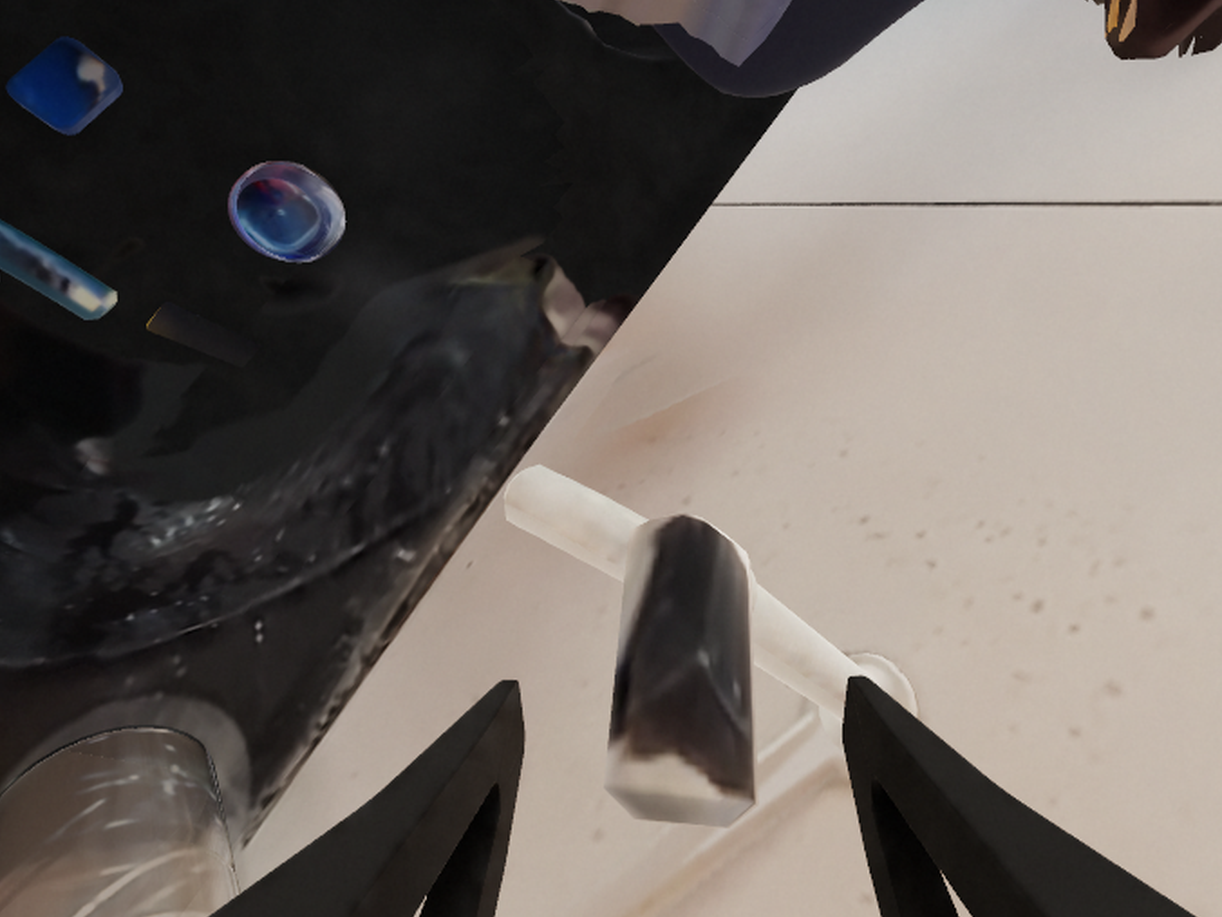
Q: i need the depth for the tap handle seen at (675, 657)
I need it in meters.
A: 0.099 m
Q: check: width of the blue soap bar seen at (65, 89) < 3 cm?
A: no
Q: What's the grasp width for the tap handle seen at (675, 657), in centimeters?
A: 2.6 cm
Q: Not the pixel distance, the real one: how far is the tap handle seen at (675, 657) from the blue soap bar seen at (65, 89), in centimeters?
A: 51.6 cm
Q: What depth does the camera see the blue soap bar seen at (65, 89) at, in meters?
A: 0.368 m
